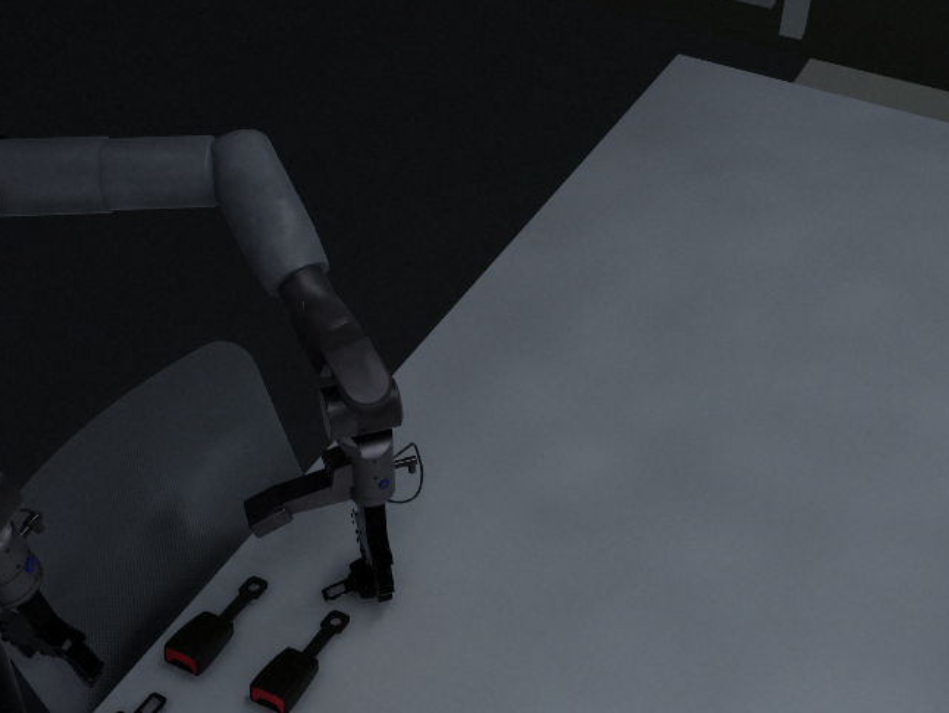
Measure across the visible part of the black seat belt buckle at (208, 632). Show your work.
Real size ≈ 15.5 cm
Endpoints: (176, 665), (262, 579)
Size in the image = √((262 - 176)² + (665 - 579)²) = 122 px
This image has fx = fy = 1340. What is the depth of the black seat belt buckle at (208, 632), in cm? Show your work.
Distance from the camera = focal length · real size / size in the image = 1340 · 15.5 / 122 = 170.2 cm
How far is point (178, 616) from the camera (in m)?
1.622
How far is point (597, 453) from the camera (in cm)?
189.1
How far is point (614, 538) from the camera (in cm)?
176.4
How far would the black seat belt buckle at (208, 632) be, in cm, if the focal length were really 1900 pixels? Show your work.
Distance from the camera = focal length · real size / size in the image = 1900 · 15.5 / 122 = 241.4 cm
